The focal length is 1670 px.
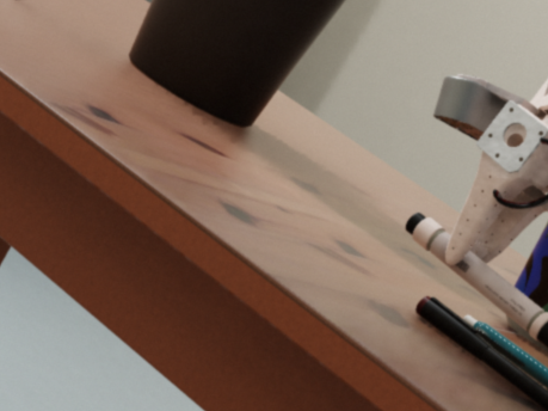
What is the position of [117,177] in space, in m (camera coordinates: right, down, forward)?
(-0.091, -0.016, 0.981)

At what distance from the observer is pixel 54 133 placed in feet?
3.324

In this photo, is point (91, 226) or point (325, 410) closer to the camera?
point (325, 410)

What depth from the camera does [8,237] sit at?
1.073m

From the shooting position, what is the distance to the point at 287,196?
119.9 centimetres

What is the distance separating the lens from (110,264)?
3.361 ft

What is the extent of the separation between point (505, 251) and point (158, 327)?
2.281ft

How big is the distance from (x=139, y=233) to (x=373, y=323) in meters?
0.164

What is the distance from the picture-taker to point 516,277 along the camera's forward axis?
4.864 feet

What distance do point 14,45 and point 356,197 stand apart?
0.357m

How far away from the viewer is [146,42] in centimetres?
138.2

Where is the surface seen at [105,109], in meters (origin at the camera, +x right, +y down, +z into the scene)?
(-0.113, -0.064, 1.122)

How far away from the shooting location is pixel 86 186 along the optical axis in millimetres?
1045

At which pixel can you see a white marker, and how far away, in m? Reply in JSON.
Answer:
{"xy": [513, 304], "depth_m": 0.956}

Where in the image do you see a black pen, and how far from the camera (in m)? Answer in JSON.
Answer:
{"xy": [430, 311], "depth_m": 1.030}

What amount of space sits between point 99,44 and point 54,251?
0.391m

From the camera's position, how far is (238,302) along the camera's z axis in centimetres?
96.9

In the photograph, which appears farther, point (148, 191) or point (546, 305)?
point (546, 305)

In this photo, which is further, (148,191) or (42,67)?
(42,67)
